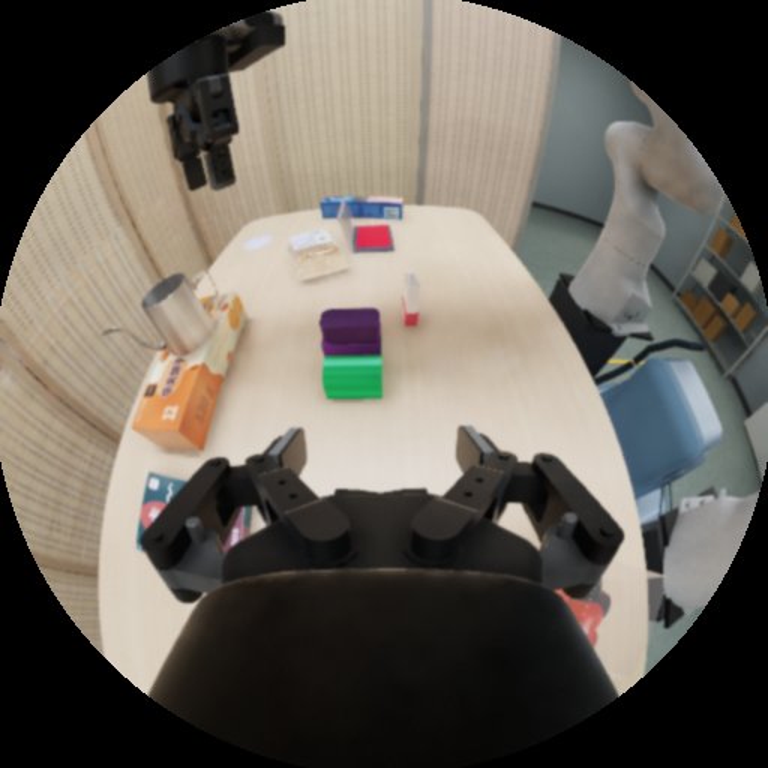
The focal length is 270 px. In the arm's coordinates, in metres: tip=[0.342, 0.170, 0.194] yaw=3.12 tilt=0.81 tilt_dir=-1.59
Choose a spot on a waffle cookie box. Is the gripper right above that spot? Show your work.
Waffle cookie box: at (167, 408)
Spot straight below the gripper: (382, 484)
Gap right in the image ≈ -0.236 m
Gap up in the image ≈ 0.049 m
Image right, in the arm's axes = (cos(yaw), sin(yaw)) = (cos(3.12), sin(3.12)) = (-1.000, 0.022)
Image up, in the arm's axes = (-sin(yaw), cos(yaw)) = (-0.022, -1.000)
Move = gap right * image right + gap up * image up = -0.236 * (-1.000, 0.022) + 0.049 * (-0.022, -1.000) = (0.235, -0.054) m
New position = tip + move = (0.342, 0.170) + (0.235, -0.054) = (0.577, 0.116) m
Length of the move = sqrt(0.235^2 + (-0.054)^2) = 0.241 m
Lined up (within 0.02 m)? 0.241 >= 0.02, so no
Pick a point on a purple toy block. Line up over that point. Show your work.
Purple toy block: at (347, 323)
Spot straight below the gripper: (382, 484)
Gap right in the image ≈ -0.033 m
Gap up in the image ≈ 0.133 m
Image right, in the arm's axes = (cos(yaw), sin(yaw)) = (cos(3.12), sin(3.12)) = (-1.000, 0.022)
Image up, in the arm's axes = (-sin(yaw), cos(yaw)) = (-0.022, -1.000)
Move = gap right * image right + gap up * image up = -0.033 * (-1.000, 0.022) + 0.133 * (-0.022, -1.000) = (0.030, -0.134) m
New position = tip + move = (0.342, 0.170) + (0.030, -0.134) = (0.372, 0.036) m
Length of the move = sqrt(0.030^2 + (-0.134)^2) = 0.137 m
Lined up to begin with (within 0.02 m)? 0.137 >= 0.02, so no
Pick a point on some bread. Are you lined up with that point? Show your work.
Bread: at (320, 245)
Spot straight below the gripper: (382, 484)
Gap right in the image ≈ -0.105 m
Gap up in the image ≈ 0.375 m
Image right, in the arm's axes = (cos(yaw), sin(yaw)) = (cos(3.12), sin(3.12)) = (-1.000, 0.022)
Image up, in the arm's axes = (-sin(yaw), cos(yaw)) = (-0.022, -1.000)
Move = gap right * image right + gap up * image up = -0.105 * (-1.000, 0.022) + 0.375 * (-0.022, -1.000) = (0.097, -0.377) m
New position = tip + move = (0.342, 0.170) + (0.097, -0.377) = (0.439, -0.207) m
Length of the move = sqrt(0.097^2 + (-0.377)^2) = 0.389 m
Lined up (within 0.02 m)? 0.389 >= 0.02, so no
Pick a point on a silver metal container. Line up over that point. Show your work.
Silver metal container: at (188, 321)
Spot straight below the gripper: (382, 484)
Gap right in the image ≈ -0.223 m
Gap up in the image ≈ 0.142 m
Image right, in the arm's axes = (cos(yaw), sin(yaw)) = (cos(3.12), sin(3.12)) = (-1.000, 0.022)
Image up, in the arm's axes = (-sin(yaw), cos(yaw)) = (-0.022, -1.000)
Move = gap right * image right + gap up * image up = -0.223 * (-1.000, 0.022) + 0.142 * (-0.022, -1.000) = (0.220, -0.147) m
New position = tip + move = (0.342, 0.170) + (0.220, -0.147) = (0.562, 0.023) m
Length of the move = sqrt(0.220^2 + (-0.147)^2) = 0.265 m
Lined up to begin with (within 0.02 m)? 0.265 >= 0.02, so no
